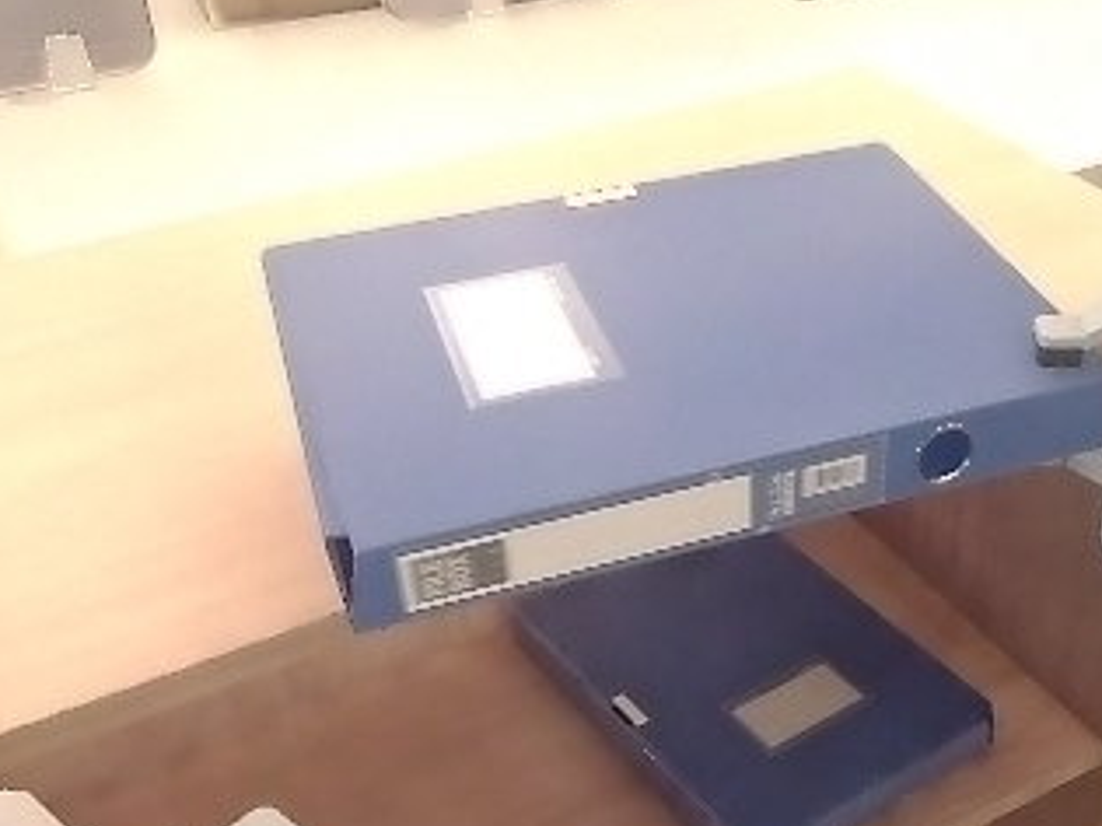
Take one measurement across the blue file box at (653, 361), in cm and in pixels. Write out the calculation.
Physical size ≈ 31.5 cm
Endpoints: (301, 443), (1022, 276)
Size in pixels = √((1022 - 301)² + (443 - 276)²) = 740 px
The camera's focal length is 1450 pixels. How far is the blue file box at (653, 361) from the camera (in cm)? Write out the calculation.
Distance = focal length × physical size / size in pixels = 1450 × 31.5 / 740 = 61.7 cm
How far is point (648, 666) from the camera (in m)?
1.111
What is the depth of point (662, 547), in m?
0.549
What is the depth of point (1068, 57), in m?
1.574
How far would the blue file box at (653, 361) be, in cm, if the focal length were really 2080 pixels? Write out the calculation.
Distance = focal length × physical size / size in pixels = 2080 × 31.5 / 740 = 88.5 cm
